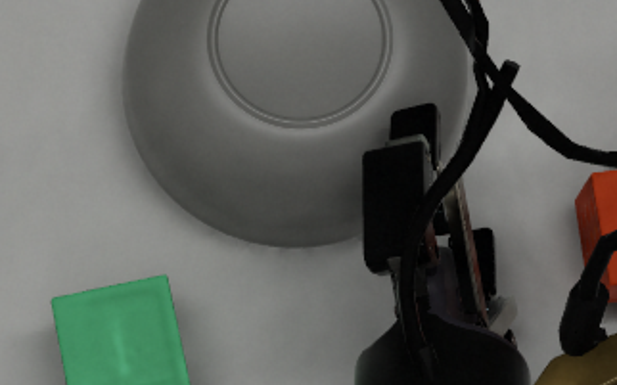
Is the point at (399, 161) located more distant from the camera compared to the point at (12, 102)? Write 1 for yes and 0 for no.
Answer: 0
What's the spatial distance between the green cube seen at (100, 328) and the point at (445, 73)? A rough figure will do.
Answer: The 3D distance between the green cube seen at (100, 328) and the point at (445, 73) comes to 0.20 metres.
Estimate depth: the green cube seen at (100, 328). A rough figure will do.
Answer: In camera coordinates, the green cube seen at (100, 328) has a depth of 0.94 metres.
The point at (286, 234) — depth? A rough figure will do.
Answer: From the lens, the point at (286, 234) is about 0.99 metres away.
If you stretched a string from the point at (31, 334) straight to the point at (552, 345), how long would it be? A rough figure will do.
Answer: Measured in 3D, the distance from the point at (31, 334) to the point at (552, 345) is 0.25 metres.
